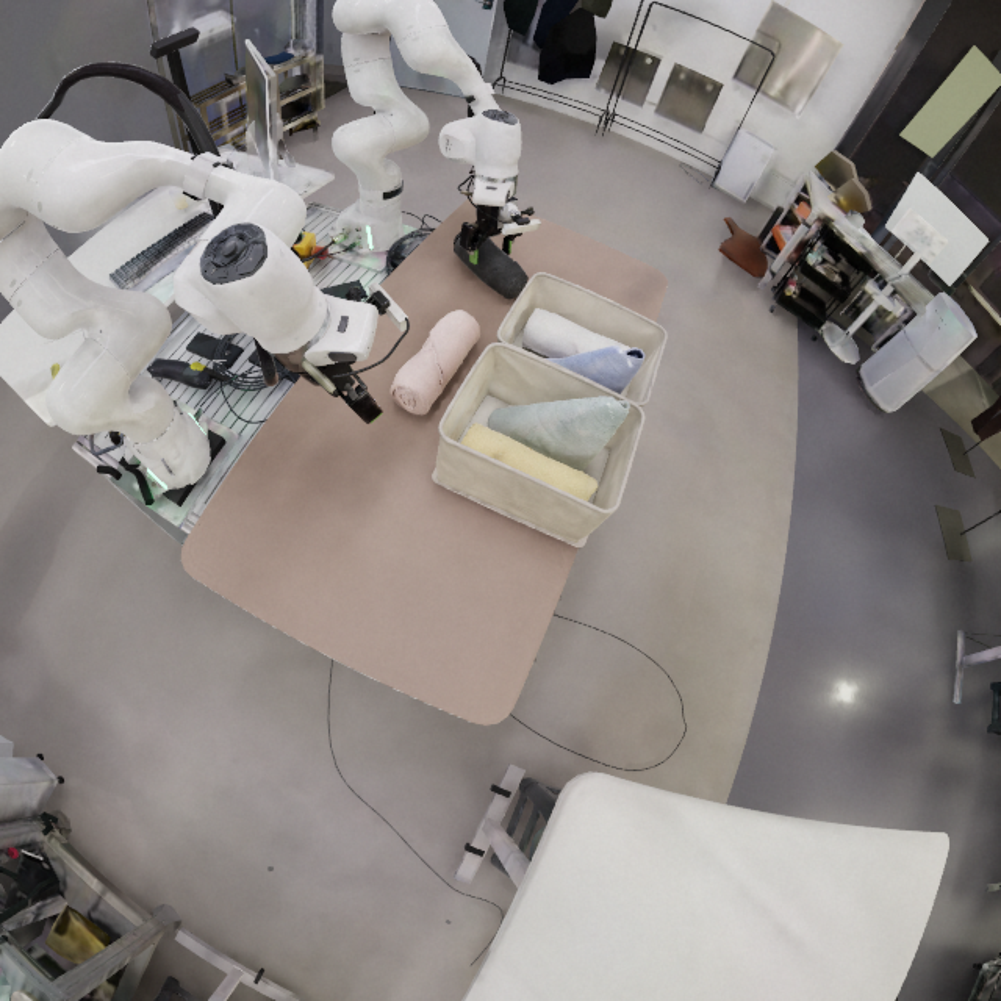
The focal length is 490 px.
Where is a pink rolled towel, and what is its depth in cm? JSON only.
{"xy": [409, 391], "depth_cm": 81.0}
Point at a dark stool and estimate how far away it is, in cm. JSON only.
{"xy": [543, 792], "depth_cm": 125.7}
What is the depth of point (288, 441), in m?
0.806
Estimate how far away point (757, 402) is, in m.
2.303
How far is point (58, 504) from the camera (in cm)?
147.2
